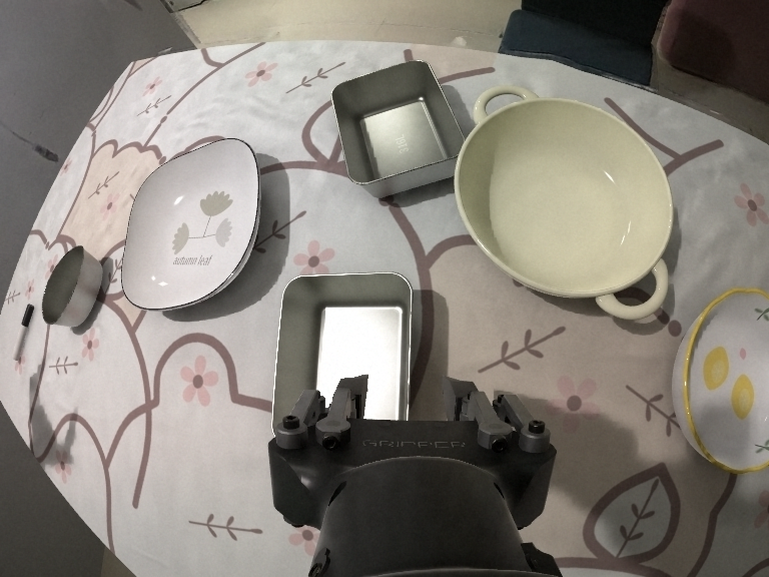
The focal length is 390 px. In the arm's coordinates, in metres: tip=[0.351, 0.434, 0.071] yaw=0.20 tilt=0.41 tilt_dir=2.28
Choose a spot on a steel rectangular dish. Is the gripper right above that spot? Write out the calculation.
Steel rectangular dish: pixel (421, 132)
Spot straight below the gripper: (420, 382)
Error right in the picture: about 0.000 m
Error up in the picture: about 0.236 m
Picture right, in the arm's axes = (cos(yaw), sin(yaw)) = (cos(0.20), sin(0.20)) = (0.980, 0.199)
Picture up, in the arm's axes = (-sin(yaw), cos(yaw)) = (-0.199, 0.980)
Move = error right * picture right + error up * picture up = 0.000 * (0.980, 0.199) + 0.236 * (-0.199, 0.980) = (-0.047, 0.231) m
New position = tip + move = (0.351, 0.434) + (-0.047, 0.231) = (0.304, 0.665) m
Length of the move = sqrt((-0.047)^2 + 0.231^2) = 0.236 m
Lined up (within 0.02 m)? 0.236 >= 0.02, so no
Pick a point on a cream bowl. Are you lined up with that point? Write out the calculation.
Cream bowl: pixel (552, 194)
Spot straight below the gripper: (420, 382)
Error right in the picture: about 0.115 m
Error up in the picture: about 0.156 m
Picture right, in the arm's axes = (cos(yaw), sin(yaw)) = (cos(0.20), sin(0.20)) = (0.980, 0.199)
Picture up, in the arm's axes = (-sin(yaw), cos(yaw)) = (-0.199, 0.980)
Move = error right * picture right + error up * picture up = 0.115 * (0.980, 0.199) + 0.156 * (-0.199, 0.980) = (0.082, 0.176) m
New position = tip + move = (0.351, 0.434) + (0.082, 0.176) = (0.433, 0.610) m
Length of the move = sqrt(0.082^2 + 0.176^2) = 0.194 m
Lined up (within 0.02 m)? 0.194 >= 0.02, so no
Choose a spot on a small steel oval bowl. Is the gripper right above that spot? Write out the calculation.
Small steel oval bowl: pixel (73, 307)
Spot straight below the gripper: (420, 382)
Error right in the picture: about -0.415 m
Error up in the picture: about 0.055 m
Picture right, in the arm's axes = (cos(yaw), sin(yaw)) = (cos(0.20), sin(0.20)) = (0.980, 0.199)
Picture up, in the arm's axes = (-sin(yaw), cos(yaw)) = (-0.199, 0.980)
Move = error right * picture right + error up * picture up = -0.415 * (0.980, 0.199) + 0.055 * (-0.199, 0.980) = (-0.418, -0.029) m
New position = tip + move = (0.351, 0.434) + (-0.418, -0.029) = (-0.067, 0.405) m
Length of the move = sqrt((-0.418)^2 + (-0.029)^2) = 0.419 m
Lined up (within 0.02 m)? 0.419 >= 0.02, so no
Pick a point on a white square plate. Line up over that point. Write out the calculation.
White square plate: pixel (200, 189)
Spot straight below the gripper: (420, 382)
Error right in the picture: about -0.249 m
Error up in the picture: about 0.200 m
Picture right, in the arm's axes = (cos(yaw), sin(yaw)) = (cos(0.20), sin(0.20)) = (0.980, 0.199)
Picture up, in the arm's axes = (-sin(yaw), cos(yaw)) = (-0.199, 0.980)
Move = error right * picture right + error up * picture up = -0.249 * (0.980, 0.199) + 0.200 * (-0.199, 0.980) = (-0.284, 0.146) m
New position = tip + move = (0.351, 0.434) + (-0.284, 0.146) = (0.067, 0.580) m
Length of the move = sqrt((-0.284)^2 + 0.146^2) = 0.319 m
Lined up already (within 0.02 m)? 0.319 >= 0.02, so no
